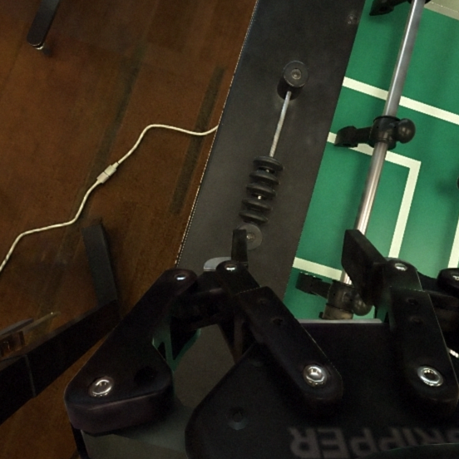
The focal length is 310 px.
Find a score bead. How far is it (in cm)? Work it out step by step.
Pixel: (262, 161)
Endpoints: (253, 159), (283, 168)
Size in the image = sqrt((283 - 253)**2 + (168 - 159)**2) = 31 px
Actual size ~ 3.1 cm
Depth = focal length * actual size / size in the image = 310 * 3.1 / 31 = 31.0 cm
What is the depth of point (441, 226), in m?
0.47
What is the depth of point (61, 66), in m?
1.16
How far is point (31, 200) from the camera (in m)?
1.12
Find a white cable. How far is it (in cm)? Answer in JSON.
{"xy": [109, 170], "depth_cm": 112.9}
